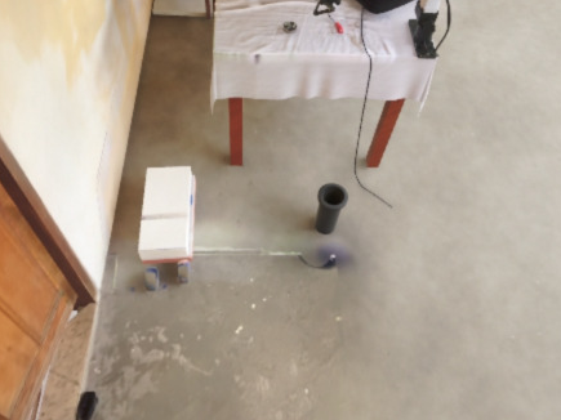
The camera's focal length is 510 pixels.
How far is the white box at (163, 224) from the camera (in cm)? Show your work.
True size ≈ 38.6 cm
Endpoints: (162, 257), (167, 167)
Size in pixels = √((167 − 162)² + (257 − 167)²) = 90 px
Depth = focal length × true size ÷ size in pixels = 510 × 38.6 ÷ 90 = 218.7 cm
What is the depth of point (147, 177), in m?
2.13
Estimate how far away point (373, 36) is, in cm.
185.9
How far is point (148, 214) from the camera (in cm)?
203.4
